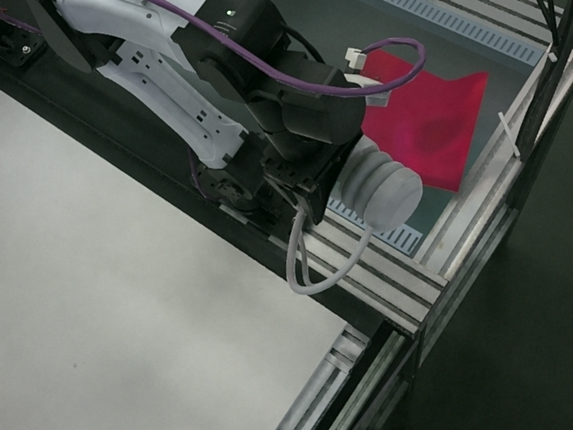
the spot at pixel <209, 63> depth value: 554 millimetres
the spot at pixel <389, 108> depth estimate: 991 millimetres
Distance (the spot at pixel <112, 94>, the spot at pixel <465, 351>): 1171 millimetres
